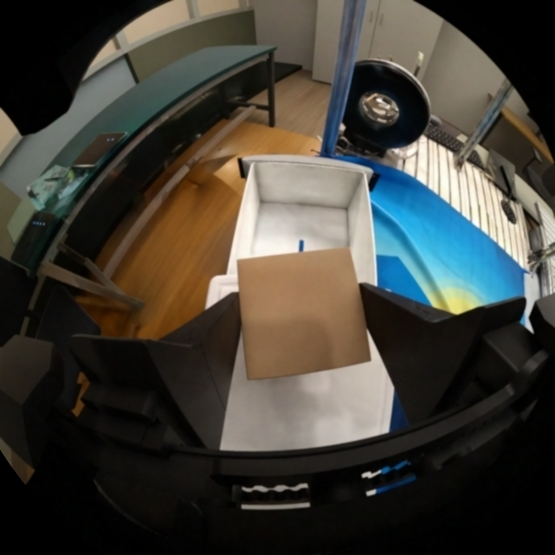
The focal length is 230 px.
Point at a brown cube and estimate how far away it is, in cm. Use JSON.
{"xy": [294, 296], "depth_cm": 10.5}
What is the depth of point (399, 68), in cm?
27.9
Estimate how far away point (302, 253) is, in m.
0.111
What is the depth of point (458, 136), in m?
0.614
